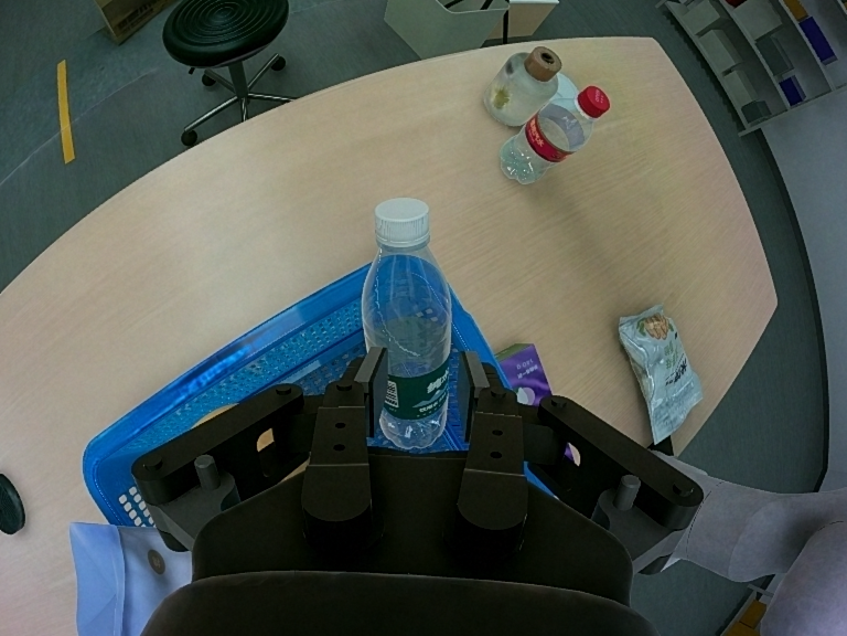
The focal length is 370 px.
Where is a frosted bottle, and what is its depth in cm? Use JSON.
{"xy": [506, 87], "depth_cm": 37.2}
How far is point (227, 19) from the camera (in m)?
0.60
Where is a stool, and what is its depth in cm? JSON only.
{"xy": [199, 39], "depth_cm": 57.3}
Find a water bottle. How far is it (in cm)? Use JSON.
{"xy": [396, 294], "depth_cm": 21.9}
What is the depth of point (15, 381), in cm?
25.1
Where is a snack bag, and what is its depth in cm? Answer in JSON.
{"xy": [674, 383], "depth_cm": 44.0}
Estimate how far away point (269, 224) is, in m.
0.35
